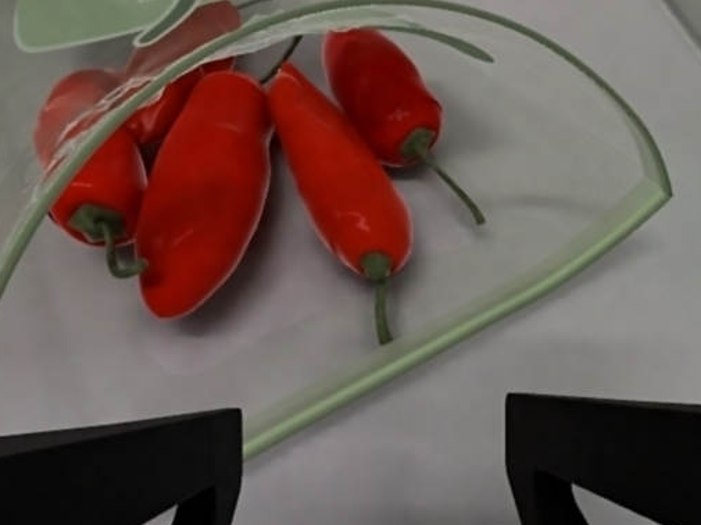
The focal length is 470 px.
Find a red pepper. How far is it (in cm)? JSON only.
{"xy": [182, 252], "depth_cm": 15.8}
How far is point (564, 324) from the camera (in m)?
0.187
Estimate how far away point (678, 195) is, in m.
0.230
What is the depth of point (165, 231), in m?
0.160
